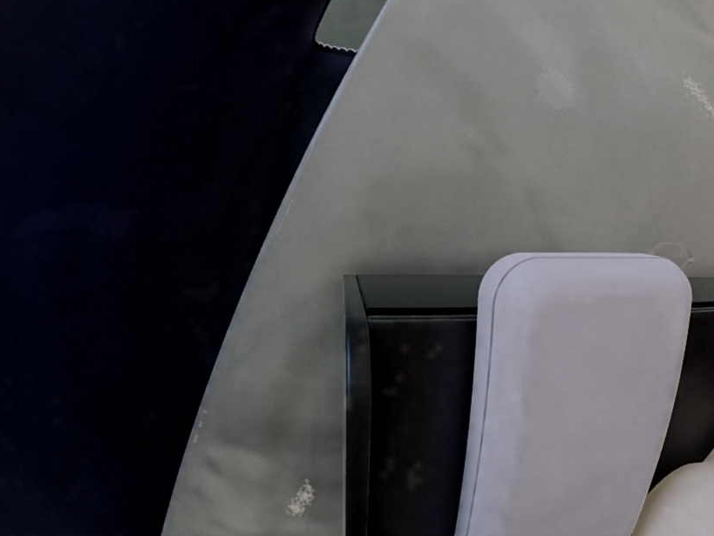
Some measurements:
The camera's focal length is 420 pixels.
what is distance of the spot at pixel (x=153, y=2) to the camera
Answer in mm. 160
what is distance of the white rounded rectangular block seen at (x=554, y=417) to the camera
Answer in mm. 69
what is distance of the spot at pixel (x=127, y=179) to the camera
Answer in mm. 207
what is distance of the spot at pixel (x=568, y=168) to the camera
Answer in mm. 158
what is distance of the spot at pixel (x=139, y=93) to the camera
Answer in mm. 188
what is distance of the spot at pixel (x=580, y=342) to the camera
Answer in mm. 67
